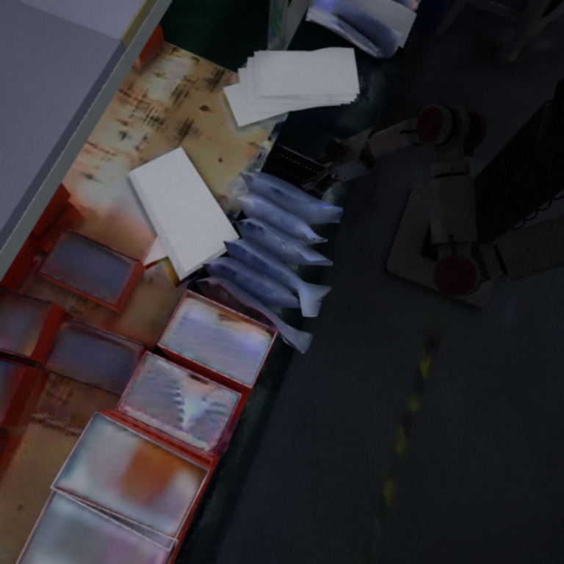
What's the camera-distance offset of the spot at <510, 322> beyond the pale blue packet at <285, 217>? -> 0.878 metres.
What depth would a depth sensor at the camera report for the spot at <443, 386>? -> 1.809 metres.
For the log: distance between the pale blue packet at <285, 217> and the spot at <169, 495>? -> 0.587 metres.
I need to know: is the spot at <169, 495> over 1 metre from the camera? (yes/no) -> No.
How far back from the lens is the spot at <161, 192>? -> 1.103 metres.
